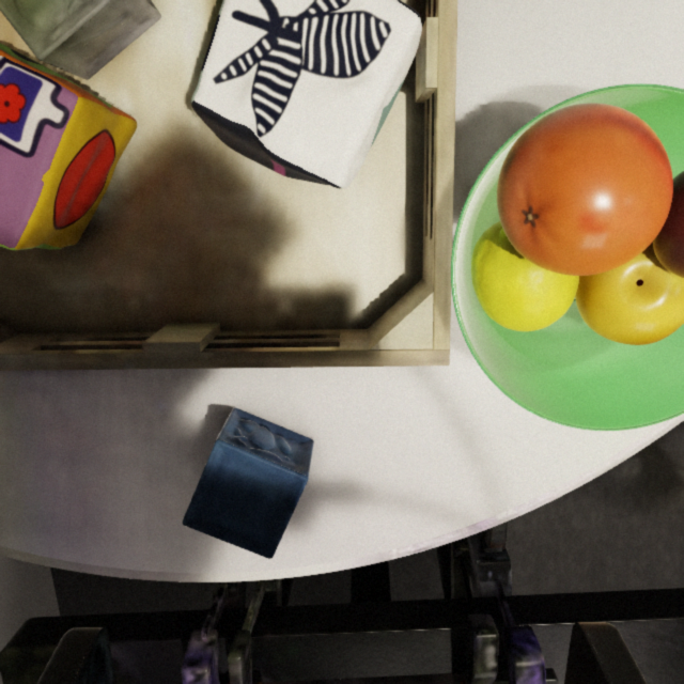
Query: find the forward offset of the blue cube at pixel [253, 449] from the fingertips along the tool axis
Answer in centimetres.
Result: 20.0 centimetres.
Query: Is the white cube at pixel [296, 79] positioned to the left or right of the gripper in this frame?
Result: Left.
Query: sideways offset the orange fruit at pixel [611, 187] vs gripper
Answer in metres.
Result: 0.103 metres to the right.
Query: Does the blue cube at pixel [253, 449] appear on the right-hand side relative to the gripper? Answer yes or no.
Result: No.
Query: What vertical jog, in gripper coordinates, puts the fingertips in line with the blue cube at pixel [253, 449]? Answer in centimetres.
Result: 7.4 centimetres down.
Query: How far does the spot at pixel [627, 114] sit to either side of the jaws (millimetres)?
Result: 114 millimetres to the right.
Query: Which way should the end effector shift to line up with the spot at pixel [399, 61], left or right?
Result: Right.
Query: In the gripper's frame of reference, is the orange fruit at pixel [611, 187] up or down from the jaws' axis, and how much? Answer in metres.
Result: 0.071 metres up.
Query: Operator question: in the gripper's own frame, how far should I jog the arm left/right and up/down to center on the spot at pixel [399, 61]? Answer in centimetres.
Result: 2.3 centimetres to the right / 11.8 centimetres up.
